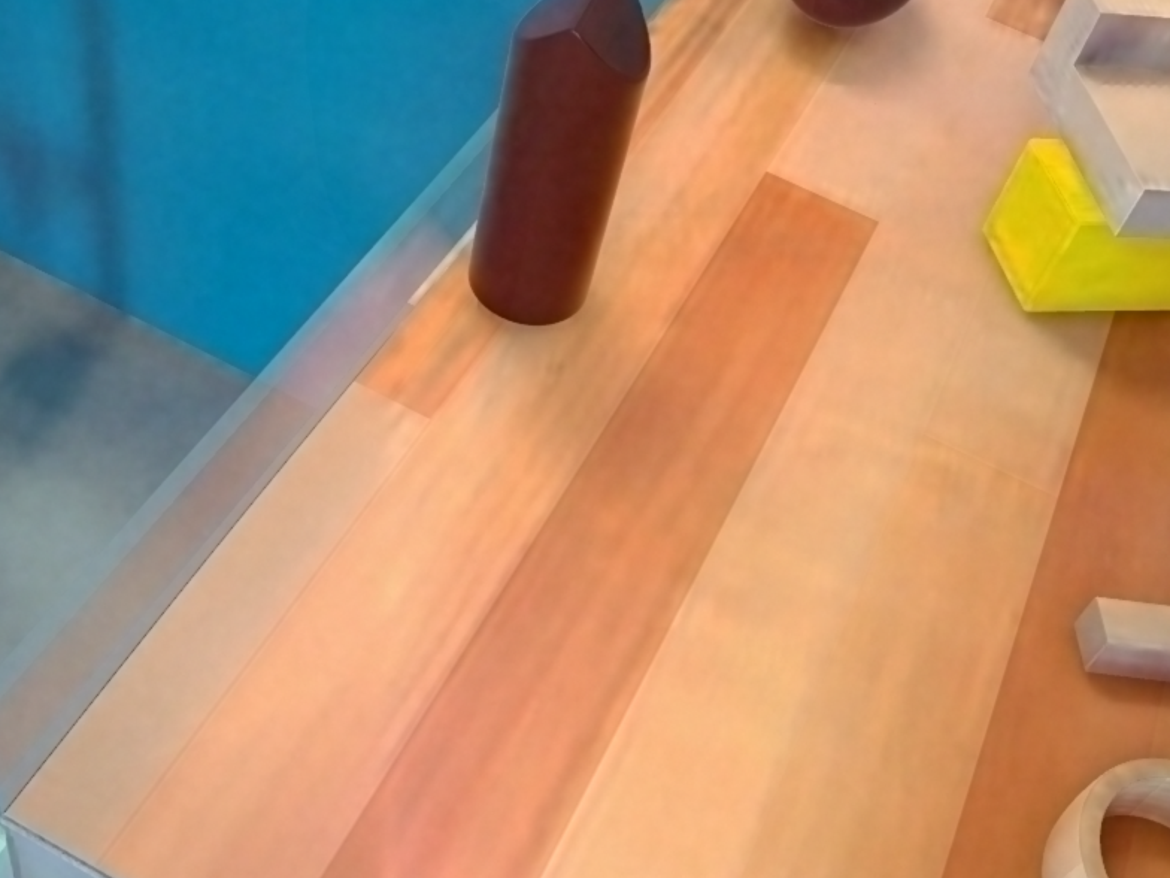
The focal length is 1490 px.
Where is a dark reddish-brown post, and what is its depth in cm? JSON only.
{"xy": [552, 227], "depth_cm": 29.7}
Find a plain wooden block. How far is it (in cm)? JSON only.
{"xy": [1140, 141], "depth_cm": 32.9}
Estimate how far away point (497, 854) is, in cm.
24.1
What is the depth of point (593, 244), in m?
0.31
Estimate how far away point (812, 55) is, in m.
0.41
